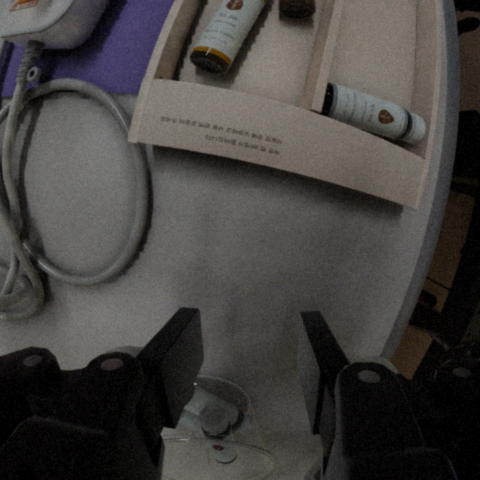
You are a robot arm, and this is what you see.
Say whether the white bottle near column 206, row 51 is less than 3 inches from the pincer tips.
Nope

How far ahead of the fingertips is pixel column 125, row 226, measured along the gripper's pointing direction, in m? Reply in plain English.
The along-axis distance from the fingertips to pixel column 125, row 226 works out to 0.069 metres.

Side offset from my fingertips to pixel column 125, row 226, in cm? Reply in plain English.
Compared with the fingertips, pixel column 125, row 226 sits off to the side by 8.7 centimetres to the left.

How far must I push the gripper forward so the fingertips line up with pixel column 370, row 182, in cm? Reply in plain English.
The forward offset of pixel column 370, row 182 from the gripper's fingertips along the tool axis is 6.0 centimetres.

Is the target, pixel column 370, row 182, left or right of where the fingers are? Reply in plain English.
Relative to my fingers, pixel column 370, row 182 is on my right.

